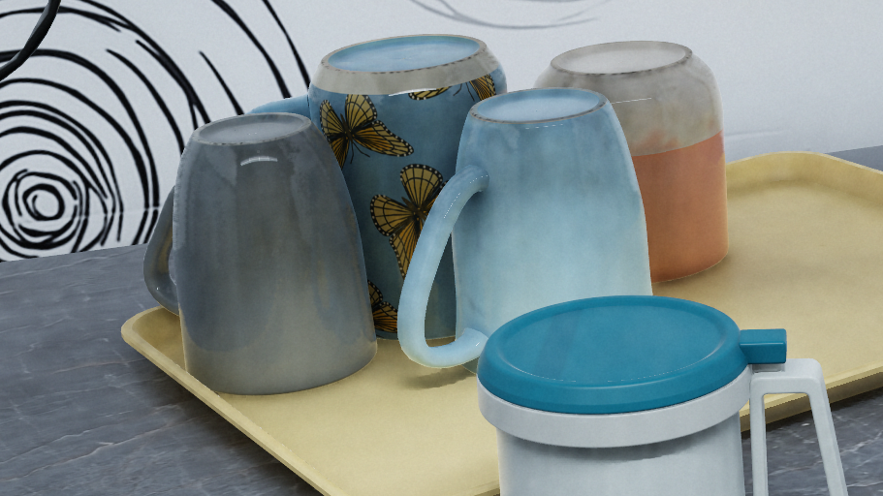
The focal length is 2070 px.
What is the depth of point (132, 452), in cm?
81.2
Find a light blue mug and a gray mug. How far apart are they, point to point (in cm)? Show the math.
Light blue mug: pixel (510, 205), depth ~ 81.2 cm
Gray mug: pixel (235, 288), depth ~ 83.0 cm
Offset across the image ~ 11.5 cm
Depth offset = 83.0 - 81.2 = 1.8 cm
Total distance = sqrt(offset across the image**2 + depth offset**2) = sqrt(11.5**2 + 1.8**2) = 11.6 cm
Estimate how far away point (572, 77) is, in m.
0.92
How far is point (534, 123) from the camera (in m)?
0.81
